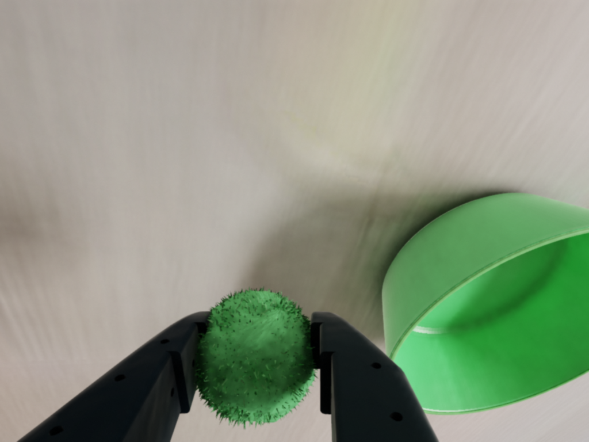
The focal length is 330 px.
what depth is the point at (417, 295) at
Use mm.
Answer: Roughly 115 mm.
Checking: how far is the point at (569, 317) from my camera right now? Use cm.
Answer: 16.1 cm or so.
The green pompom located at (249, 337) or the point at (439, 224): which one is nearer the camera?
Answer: I'd say the green pompom located at (249, 337).
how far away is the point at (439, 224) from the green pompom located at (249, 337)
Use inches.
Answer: Best guess: 3.8 in.
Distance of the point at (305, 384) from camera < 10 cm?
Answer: yes
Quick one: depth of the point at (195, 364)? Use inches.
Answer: The camera is 2.6 in from the point at (195, 364).
